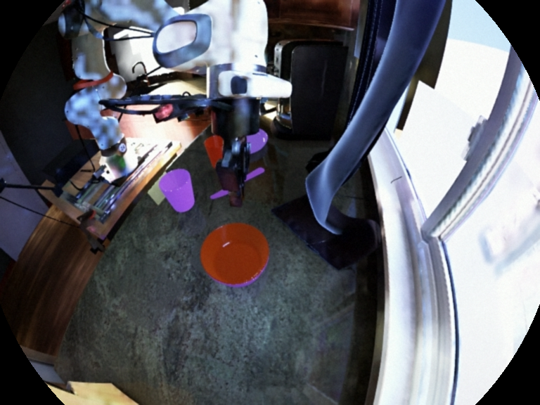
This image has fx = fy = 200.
Question: the countertop appliance at (326, 74) or the spot at (153, 17) nearer to camera
[1] the spot at (153, 17) [2] the countertop appliance at (326, 74)
Answer: [1] the spot at (153, 17)

Question: Compute the depth of the spot at (55, 167) in camera coordinates.
[1] 30.9 centimeters [2] 66.4 centimeters
Answer: [2] 66.4 centimeters

Question: Is the orange bowl at (247, 255) or is the purple cup at (171, 182) the farther one from the camera?
[1] the purple cup [2] the orange bowl
Answer: [1] the purple cup

Question: How far from the camera would you say the blue curtain at (396, 46) is?
[1] 15.3 centimeters [2] 4.9 centimeters [3] 8.7 centimeters [4] 27.1 centimeters
Answer: [1] 15.3 centimeters

Question: how about the spot at (246, 38), is it farther than 32 centimeters from the camera
[1] No [2] Yes
Answer: [1] No

